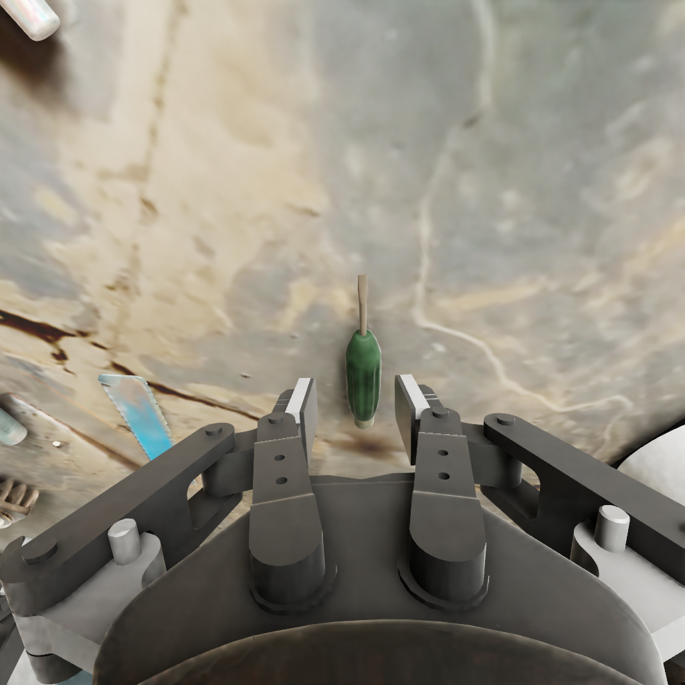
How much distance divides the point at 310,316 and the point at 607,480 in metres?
0.11

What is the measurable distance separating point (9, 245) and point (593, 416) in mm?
286

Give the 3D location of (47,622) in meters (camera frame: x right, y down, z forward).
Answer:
(-0.052, 0.049, 0.063)

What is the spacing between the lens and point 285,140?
10.5 centimetres

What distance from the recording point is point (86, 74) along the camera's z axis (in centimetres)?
9.4

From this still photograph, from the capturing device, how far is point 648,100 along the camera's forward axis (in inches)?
3.80

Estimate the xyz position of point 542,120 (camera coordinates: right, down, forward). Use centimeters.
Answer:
(5.6, -6.2, 10.0)

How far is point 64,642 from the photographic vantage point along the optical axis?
0.06 m

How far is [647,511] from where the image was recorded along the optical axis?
0.231ft

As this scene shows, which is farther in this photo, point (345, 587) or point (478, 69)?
point (478, 69)

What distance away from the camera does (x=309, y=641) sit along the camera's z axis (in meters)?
0.03

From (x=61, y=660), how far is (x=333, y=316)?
0.12m

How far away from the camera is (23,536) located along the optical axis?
26.4 centimetres

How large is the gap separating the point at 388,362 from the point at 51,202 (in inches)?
5.63

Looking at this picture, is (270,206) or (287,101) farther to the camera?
(270,206)

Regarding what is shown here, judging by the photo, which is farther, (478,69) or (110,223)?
(110,223)

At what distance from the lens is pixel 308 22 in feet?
0.28
